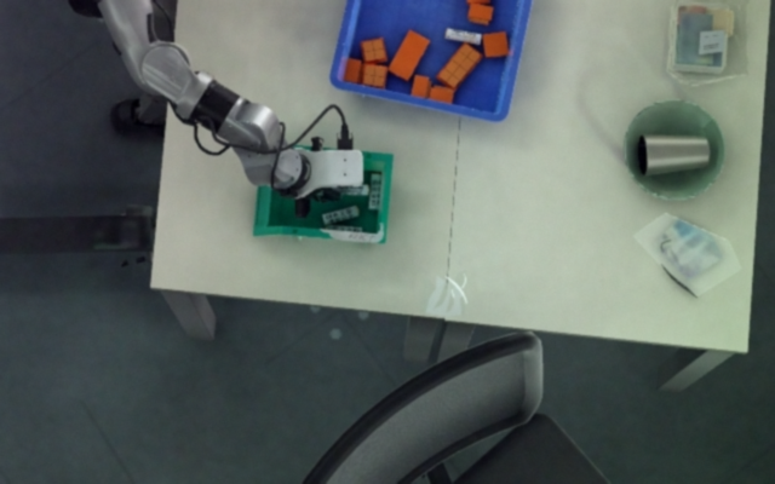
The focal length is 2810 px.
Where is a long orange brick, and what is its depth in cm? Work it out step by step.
Pixel: (397, 68)
Edge pixels: (397, 76), (420, 35)
Span in pixels = √((420 − 397)² + (76 − 35)²) = 47 px
Real span ≈ 6.5 cm
Depth = focal length × real span ÷ span in pixels = 2810 × 6.5 ÷ 47 = 388.6 cm
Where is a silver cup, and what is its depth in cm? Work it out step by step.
Pixel: (664, 151)
Edge pixels: (638, 155), (709, 155)
Span in pixels = 709 − 638 = 71 px
Real span ≈ 10.0 cm
Depth = focal length × real span ÷ span in pixels = 2810 × 10.0 ÷ 71 = 395.8 cm
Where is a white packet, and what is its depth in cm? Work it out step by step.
Pixel: (707, 257)
Edge pixels: (661, 216), (720, 282)
Span in pixels = √((720 − 661)² + (282 − 216)²) = 89 px
Real span ≈ 12.1 cm
Depth = focal length × real span ÷ span in pixels = 2810 × 12.1 ÷ 89 = 382.0 cm
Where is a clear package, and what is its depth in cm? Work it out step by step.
Pixel: (693, 46)
Edge pixels: (669, 43), (748, 43)
Span in pixels = 748 − 669 = 79 px
Real span ≈ 10.6 cm
Depth = focal length × real span ÷ span in pixels = 2810 × 10.6 ÷ 79 = 377.0 cm
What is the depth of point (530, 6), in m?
3.830
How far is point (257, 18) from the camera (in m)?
3.889
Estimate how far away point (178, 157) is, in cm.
386.2
